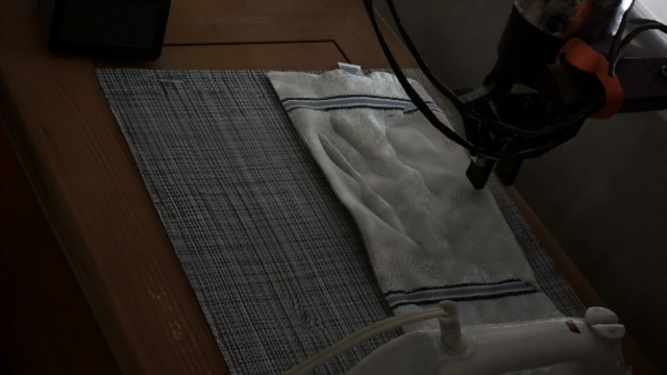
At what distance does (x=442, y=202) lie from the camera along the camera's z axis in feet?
3.55

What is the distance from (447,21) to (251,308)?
20.81 inches

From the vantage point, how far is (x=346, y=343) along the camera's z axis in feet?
2.45

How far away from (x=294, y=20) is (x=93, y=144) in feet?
1.00

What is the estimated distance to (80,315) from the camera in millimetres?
1024

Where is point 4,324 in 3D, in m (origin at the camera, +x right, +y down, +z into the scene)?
(-0.302, 0.126, 1.183)

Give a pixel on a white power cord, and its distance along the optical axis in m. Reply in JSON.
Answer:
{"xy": [386, 325], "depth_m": 0.741}

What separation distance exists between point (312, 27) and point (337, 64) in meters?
0.05

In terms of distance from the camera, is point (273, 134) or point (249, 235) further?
point (273, 134)

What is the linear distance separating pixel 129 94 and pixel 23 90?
0.09 metres

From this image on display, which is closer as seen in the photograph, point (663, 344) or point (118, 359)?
point (118, 359)

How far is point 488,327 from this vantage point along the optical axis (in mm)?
810

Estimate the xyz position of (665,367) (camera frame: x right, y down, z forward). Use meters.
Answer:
(0.292, 0.158, 1.130)

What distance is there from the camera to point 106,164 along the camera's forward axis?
998 mm

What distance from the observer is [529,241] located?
1095 mm

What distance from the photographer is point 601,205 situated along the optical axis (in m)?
1.18

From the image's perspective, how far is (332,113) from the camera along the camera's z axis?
113.2 centimetres

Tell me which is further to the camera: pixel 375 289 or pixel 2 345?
pixel 2 345
